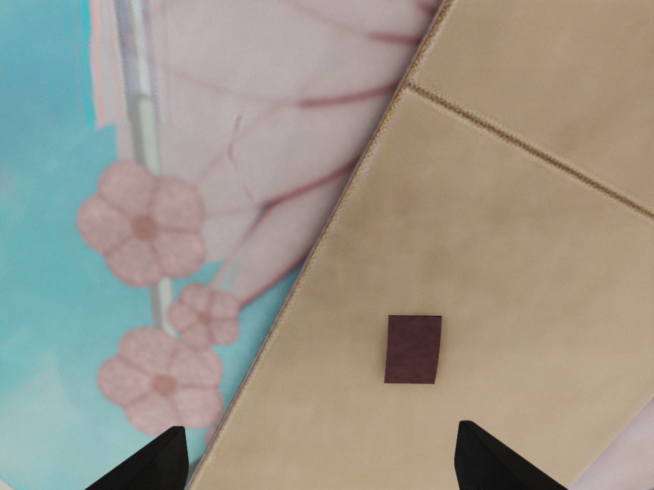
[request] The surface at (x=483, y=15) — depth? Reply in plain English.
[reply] From the lens, the surface at (x=483, y=15) is about 14.8 cm away.
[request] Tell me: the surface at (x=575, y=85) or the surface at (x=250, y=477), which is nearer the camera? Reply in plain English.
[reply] Depth-wise, of the surface at (x=575, y=85) and the surface at (x=250, y=477), the nearer is the surface at (x=575, y=85).
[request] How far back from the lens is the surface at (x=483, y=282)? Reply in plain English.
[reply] The depth of the surface at (x=483, y=282) is 18.1 cm.
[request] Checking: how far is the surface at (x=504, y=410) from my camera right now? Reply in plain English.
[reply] Along the camera's viewing axis, the surface at (x=504, y=410) is 20.2 cm out.
